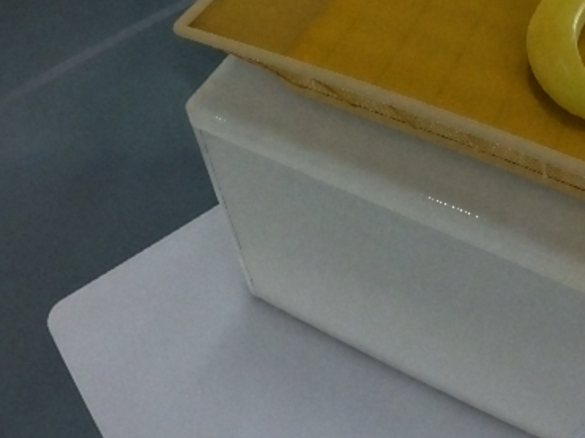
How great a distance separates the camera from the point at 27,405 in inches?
56.80

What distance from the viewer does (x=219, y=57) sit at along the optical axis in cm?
206.7

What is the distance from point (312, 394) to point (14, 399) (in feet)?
3.637

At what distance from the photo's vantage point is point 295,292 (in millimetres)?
646

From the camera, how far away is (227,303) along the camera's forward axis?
2.390 feet

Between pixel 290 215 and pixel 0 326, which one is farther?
pixel 0 326

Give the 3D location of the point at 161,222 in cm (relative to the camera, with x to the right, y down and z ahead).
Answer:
(-36.1, 1.3, 171.6)

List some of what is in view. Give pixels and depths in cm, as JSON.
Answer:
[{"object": "white box", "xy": [413, 226], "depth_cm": 42.1}, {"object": "yellow banana", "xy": [546, 60], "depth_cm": 39.4}]

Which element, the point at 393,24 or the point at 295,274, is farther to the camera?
the point at 295,274

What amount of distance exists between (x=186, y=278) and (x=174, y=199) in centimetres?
103.4

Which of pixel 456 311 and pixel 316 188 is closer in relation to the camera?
pixel 316 188

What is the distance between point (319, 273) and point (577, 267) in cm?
26.3

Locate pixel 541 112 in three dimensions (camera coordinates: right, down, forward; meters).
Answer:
(0.173, -0.070, 0.407)

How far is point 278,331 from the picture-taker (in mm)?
703

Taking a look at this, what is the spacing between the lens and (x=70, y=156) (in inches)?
74.36

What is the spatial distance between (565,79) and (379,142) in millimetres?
134

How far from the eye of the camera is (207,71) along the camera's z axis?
203.4 cm

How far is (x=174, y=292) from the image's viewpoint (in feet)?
2.437
